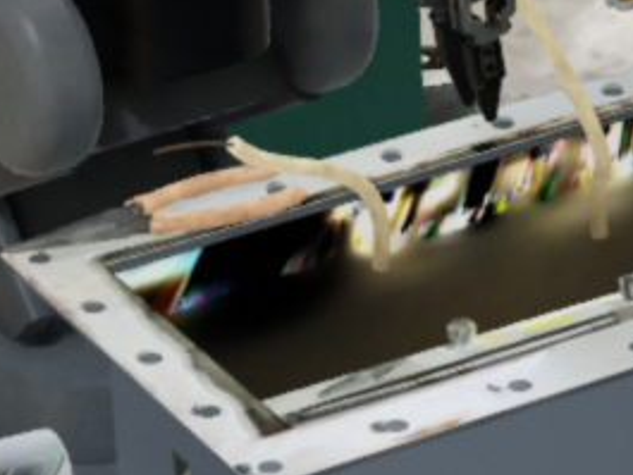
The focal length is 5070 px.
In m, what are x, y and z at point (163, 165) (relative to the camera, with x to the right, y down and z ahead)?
(-0.111, -0.052, 3.671)

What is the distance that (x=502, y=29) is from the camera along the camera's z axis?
303.9 cm

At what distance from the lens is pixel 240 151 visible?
3.028 meters

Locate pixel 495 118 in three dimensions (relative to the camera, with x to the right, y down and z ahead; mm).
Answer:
(109, -73, 3090)

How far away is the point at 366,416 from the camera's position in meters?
2.893

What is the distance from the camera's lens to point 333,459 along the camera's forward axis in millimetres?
2852

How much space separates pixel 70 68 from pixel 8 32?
0.048 metres

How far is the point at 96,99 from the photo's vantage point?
11.148 ft

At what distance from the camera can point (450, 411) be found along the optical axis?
289.3 cm

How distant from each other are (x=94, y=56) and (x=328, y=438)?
59.4 cm

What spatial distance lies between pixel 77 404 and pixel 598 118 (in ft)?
1.738

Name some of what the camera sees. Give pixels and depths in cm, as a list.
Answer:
- grey rectangular metal housing (80, 275): 305.9 cm
- orange handled pliers (146, 216): 309.4 cm
- beige bent tube (598, 175): 320.1 cm

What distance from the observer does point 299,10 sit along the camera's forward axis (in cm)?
348.2

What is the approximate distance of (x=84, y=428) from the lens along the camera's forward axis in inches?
140.63
